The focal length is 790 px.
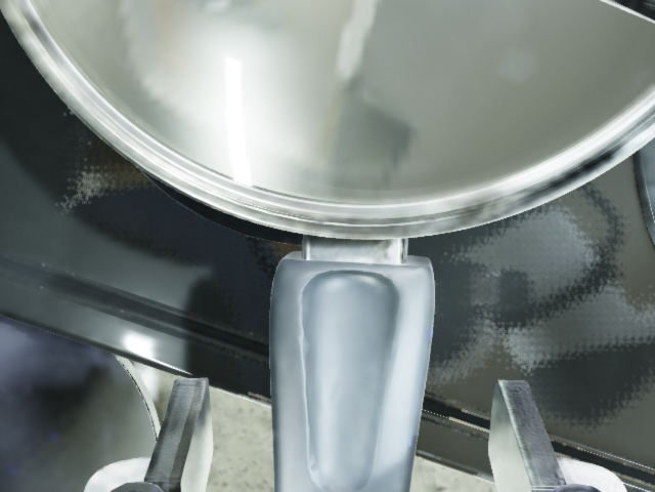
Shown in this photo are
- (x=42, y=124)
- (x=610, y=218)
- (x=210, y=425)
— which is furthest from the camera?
(x=42, y=124)

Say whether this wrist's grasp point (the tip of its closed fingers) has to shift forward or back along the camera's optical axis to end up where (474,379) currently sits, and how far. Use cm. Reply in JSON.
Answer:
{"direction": "forward", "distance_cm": 9.6}

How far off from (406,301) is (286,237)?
0.096 metres

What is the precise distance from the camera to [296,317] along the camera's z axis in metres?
0.196

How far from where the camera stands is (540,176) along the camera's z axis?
0.174 m

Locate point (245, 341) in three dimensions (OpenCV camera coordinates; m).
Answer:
(-0.031, 0.035, 0.291)

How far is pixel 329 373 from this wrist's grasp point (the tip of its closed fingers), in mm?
10

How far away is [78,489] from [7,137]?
0.433 feet

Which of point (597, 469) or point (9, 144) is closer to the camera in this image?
point (597, 469)

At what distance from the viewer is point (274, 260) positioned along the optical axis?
0.289 meters

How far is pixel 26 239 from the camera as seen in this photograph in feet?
0.985

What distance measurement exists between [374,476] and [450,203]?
68mm

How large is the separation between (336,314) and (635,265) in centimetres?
12.8

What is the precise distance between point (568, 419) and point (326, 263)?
5.20 inches

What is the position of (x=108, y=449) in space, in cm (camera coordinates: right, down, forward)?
(-8.2, 7.6, 29.3)

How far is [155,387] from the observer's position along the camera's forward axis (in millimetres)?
354

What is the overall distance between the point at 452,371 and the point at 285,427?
0.354 ft

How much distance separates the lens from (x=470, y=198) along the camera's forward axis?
17.7 centimetres

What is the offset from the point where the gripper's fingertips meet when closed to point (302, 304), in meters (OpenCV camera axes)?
(-0.011, -0.021, 0.008)

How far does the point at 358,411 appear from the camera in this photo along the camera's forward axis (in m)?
0.195

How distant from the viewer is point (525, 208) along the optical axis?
0.581 feet

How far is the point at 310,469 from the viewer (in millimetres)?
191

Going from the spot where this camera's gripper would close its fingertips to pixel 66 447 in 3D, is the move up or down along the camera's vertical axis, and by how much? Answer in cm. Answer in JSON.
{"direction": "down", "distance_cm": 3.3}

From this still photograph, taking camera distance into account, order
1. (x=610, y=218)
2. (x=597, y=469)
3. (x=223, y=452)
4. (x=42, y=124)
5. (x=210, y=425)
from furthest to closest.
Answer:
1. (x=223, y=452)
2. (x=42, y=124)
3. (x=610, y=218)
4. (x=210, y=425)
5. (x=597, y=469)

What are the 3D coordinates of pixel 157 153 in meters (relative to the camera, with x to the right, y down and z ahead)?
(-0.040, -0.022, 0.184)

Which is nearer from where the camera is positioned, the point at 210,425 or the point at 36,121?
the point at 210,425

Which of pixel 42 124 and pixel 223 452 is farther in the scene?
pixel 223 452
